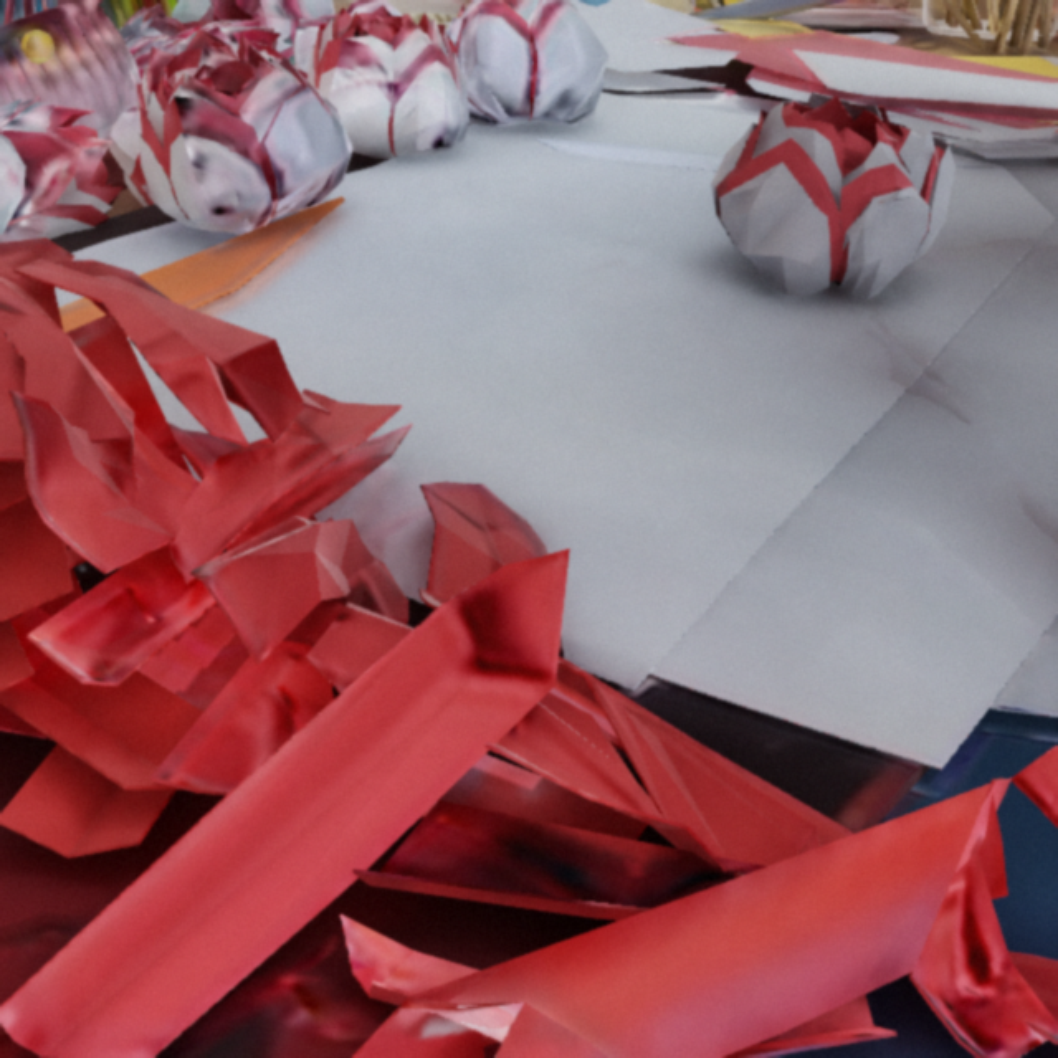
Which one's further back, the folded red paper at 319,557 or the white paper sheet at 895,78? white paper sheet
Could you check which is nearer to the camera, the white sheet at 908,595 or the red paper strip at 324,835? red paper strip
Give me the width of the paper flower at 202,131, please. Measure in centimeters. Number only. 5.3
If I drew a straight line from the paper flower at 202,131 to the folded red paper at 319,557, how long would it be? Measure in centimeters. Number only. 24.8
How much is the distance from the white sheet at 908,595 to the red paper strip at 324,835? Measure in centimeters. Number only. 14.3
